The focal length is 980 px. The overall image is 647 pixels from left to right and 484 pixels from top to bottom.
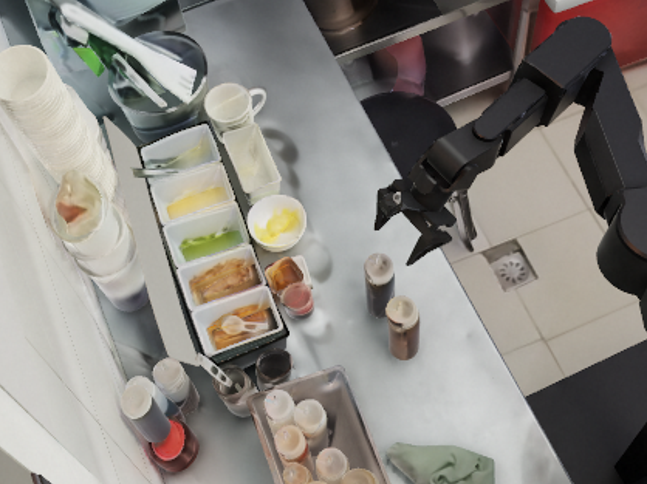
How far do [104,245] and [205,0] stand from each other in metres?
0.770

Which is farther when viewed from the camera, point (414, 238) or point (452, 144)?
point (414, 238)

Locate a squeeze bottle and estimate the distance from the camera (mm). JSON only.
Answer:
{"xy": [297, 453], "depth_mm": 1477}

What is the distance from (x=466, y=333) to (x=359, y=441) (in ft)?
0.901

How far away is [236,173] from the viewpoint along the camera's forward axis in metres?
1.905

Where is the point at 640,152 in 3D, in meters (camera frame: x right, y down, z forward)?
(0.477, -0.135, 1.494)

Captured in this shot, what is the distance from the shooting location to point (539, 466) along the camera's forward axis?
1595 millimetres

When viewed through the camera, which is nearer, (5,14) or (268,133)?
(268,133)

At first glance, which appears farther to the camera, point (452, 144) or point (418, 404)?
point (418, 404)

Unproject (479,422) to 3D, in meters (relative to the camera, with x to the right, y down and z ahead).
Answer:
(0.260, 0.303, 1.637)

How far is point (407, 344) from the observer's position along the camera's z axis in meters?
1.631

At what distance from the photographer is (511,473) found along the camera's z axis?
5.224 feet

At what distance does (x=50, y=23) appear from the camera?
189.5 centimetres

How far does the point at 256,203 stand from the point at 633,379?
1.050 m

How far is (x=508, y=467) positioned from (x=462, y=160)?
0.519 meters

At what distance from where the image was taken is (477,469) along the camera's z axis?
1.570m

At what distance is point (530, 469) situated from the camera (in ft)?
5.230

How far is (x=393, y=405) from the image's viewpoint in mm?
1661
